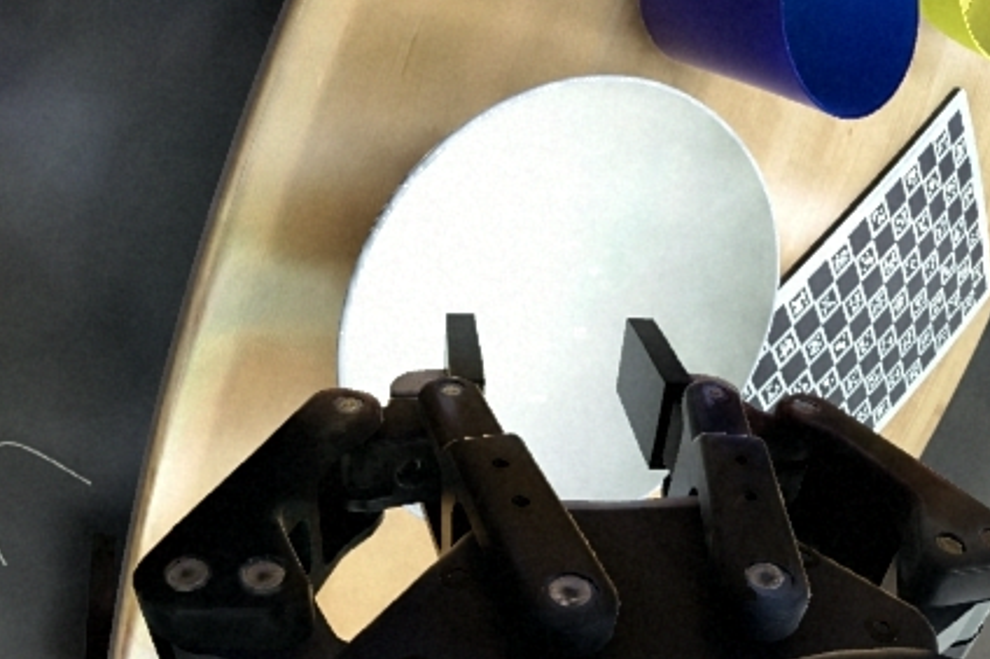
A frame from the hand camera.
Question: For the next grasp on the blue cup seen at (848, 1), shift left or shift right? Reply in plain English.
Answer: Right.

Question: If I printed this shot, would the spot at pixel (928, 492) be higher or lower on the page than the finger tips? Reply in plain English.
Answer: In the shot, the spot at pixel (928, 492) appears lower than the finger tips.

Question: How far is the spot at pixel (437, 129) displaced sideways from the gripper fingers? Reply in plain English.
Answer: I'd say 2.7 cm left.

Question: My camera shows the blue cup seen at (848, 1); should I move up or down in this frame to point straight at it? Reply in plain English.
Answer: The gripper should go up.

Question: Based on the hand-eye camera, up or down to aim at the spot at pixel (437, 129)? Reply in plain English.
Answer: Up, in its own frame.

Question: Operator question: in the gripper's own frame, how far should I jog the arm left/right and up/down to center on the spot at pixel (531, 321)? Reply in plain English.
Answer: It's 1.3 cm right and 4.4 cm down.

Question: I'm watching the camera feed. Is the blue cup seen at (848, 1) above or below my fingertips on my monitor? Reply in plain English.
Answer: In the camera image, the blue cup seen at (848, 1) is above the fingertips.

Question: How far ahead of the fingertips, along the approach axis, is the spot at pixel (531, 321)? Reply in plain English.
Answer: 12.0 cm forward.

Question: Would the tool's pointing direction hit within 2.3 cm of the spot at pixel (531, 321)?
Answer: no

